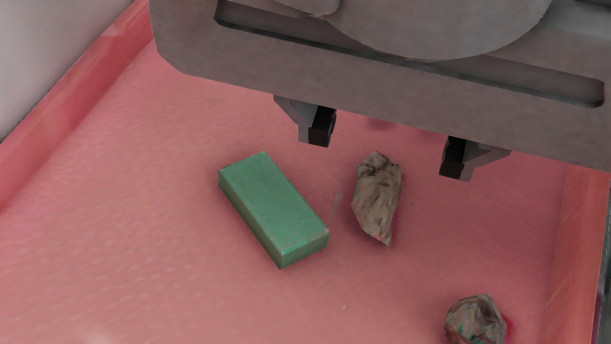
[request] Looking at the picture, what's the actual width of the green block located at (258, 181)? Give it in m.
[reply] That'd be about 0.031 metres.
[request] what length is the green block located at (258, 181)
Give it in m.
[reply] 0.063 metres, roughly.
